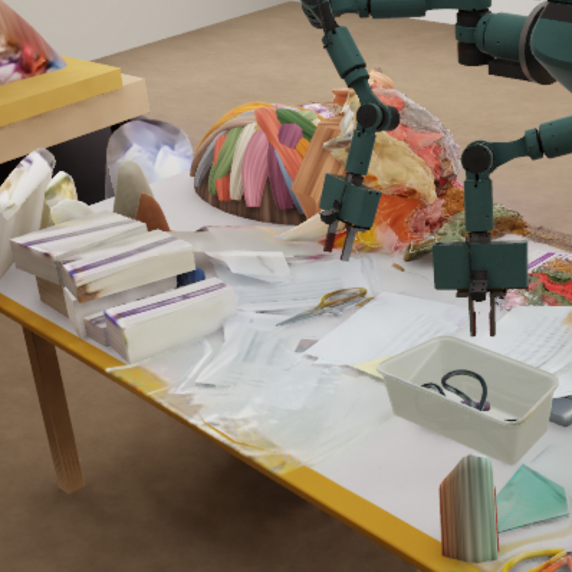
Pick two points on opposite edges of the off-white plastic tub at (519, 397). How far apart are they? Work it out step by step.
Actual size ~ 29.8 cm
Opposite edges: (388, 358), (547, 426)
Size in the image = sqrt((547 - 388)**2 + (426 - 358)**2) = 173 px
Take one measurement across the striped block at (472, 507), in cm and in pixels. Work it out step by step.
Actual size ~ 8.2 cm
Opposite edges: (439, 509), (497, 506)
Size in the image = sqrt((497 - 439)**2 + (509 - 506)**2) = 58 px
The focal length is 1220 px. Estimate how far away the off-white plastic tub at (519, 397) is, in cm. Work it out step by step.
Depth = focal length * actual size / size in the image = 1220 * 29.8 / 173 = 210.2 cm
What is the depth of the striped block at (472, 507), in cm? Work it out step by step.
Depth = focal length * actual size / size in the image = 1220 * 8.2 / 58 = 172.5 cm
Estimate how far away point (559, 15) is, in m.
2.302
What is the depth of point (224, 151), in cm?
296.1
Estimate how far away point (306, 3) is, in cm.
247.1
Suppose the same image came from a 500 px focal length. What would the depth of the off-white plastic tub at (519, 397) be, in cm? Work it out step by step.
Depth = focal length * actual size / size in the image = 500 * 29.8 / 173 = 86.1 cm
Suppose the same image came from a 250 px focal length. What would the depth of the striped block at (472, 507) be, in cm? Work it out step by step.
Depth = focal length * actual size / size in the image = 250 * 8.2 / 58 = 35.3 cm
